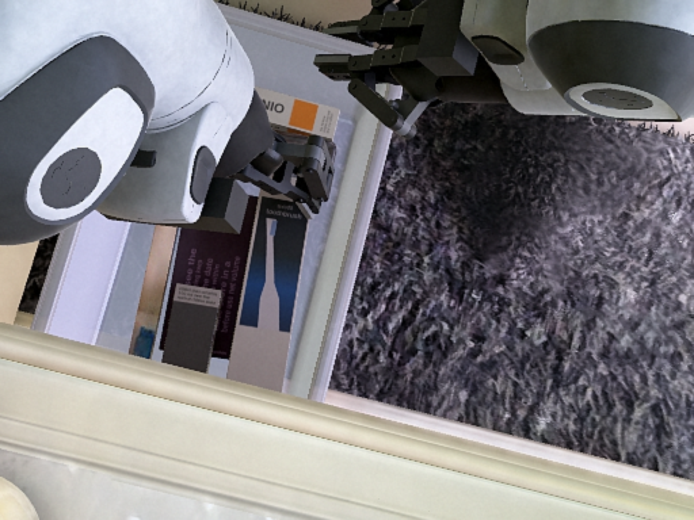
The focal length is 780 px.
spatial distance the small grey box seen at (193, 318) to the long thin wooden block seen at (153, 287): 5.1 centimeters.
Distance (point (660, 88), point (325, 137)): 36.5 centimeters.
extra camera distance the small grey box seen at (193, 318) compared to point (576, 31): 28.4 centimeters.
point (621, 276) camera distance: 79.0 centimeters.
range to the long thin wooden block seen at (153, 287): 64.5 centimeters.
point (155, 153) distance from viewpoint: 43.0 centimeters.
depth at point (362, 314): 75.9 centimeters.
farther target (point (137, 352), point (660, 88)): Point (137, 352).
